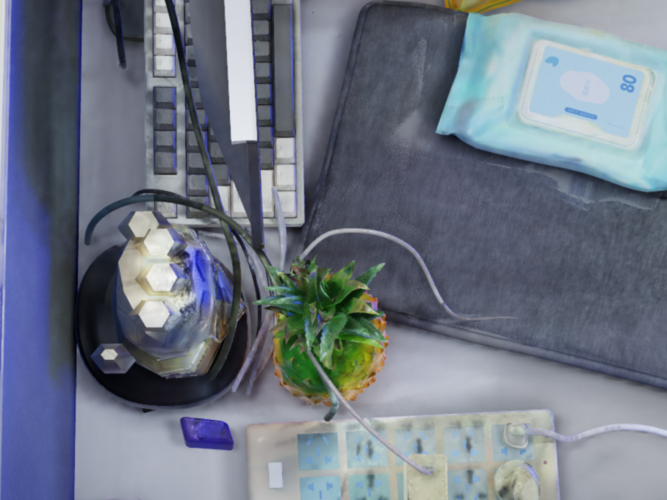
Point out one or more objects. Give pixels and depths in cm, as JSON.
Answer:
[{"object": "off-white plug", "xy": [516, 481], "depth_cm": 170.6}, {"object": "pineapple", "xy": [308, 301], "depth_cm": 160.7}]

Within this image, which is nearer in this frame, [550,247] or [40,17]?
[40,17]

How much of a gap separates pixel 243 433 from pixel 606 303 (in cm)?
33.1

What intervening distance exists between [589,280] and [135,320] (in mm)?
448

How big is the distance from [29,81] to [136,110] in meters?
0.338

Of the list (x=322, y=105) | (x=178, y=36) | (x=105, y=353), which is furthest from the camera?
(x=322, y=105)

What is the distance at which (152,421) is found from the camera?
1.774 m

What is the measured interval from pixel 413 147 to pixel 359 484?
296 millimetres

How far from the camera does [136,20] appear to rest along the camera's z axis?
5.993 feet

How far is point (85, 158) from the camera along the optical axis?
5.951 feet

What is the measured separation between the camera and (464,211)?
5.852 ft

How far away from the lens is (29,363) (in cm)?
147.7

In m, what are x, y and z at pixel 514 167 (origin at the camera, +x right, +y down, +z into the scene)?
(0.157, -0.071, 1.792)

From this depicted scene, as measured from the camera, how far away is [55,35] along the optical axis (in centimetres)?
164.0

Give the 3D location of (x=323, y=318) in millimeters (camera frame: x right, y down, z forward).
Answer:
(-8, 53, 1588)

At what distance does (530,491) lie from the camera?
66.83 inches

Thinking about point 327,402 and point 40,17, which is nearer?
point 40,17

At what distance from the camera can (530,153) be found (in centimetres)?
175.8
